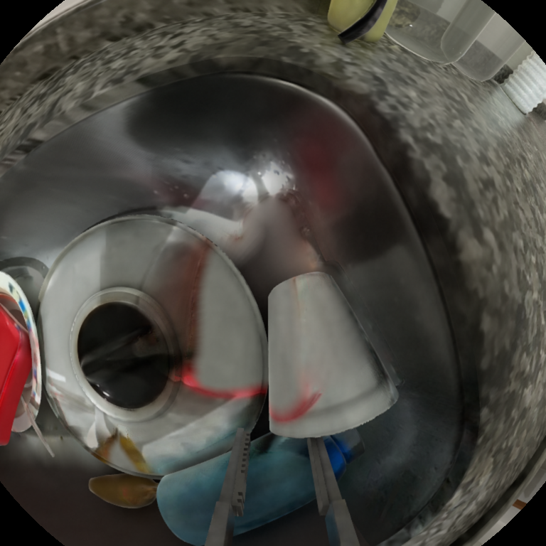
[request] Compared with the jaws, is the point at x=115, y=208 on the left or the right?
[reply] left
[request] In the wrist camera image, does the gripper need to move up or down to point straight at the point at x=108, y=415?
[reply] down
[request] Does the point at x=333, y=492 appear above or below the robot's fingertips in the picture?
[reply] below
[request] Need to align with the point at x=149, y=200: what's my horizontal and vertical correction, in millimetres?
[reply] left 116 millimeters, up 155 millimeters
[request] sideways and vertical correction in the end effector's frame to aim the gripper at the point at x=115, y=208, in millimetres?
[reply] left 149 millimeters, up 150 millimeters
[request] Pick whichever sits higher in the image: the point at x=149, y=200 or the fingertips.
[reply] the point at x=149, y=200
